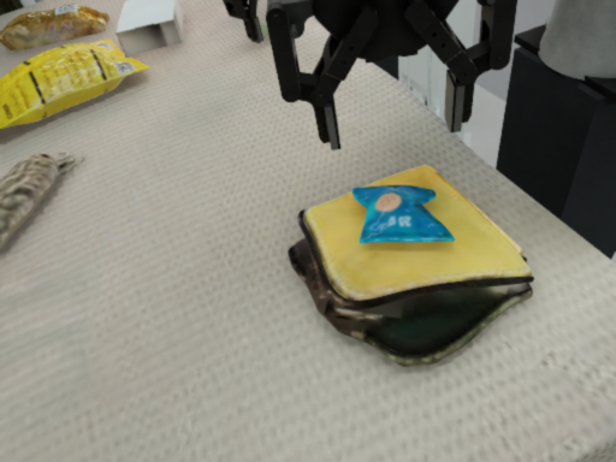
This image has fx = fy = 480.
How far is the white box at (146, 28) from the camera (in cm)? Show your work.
Physical span: about 10.1 cm
Edge pixels: (117, 28), (182, 28)
Span in pixels = 182 - 117 = 65 px
Distance = focal length * physical span / span in pixels = 480 * 10.1 / 65 = 74.6 cm
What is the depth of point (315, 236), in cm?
40.6
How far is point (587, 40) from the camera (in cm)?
51.5
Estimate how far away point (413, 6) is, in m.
0.256
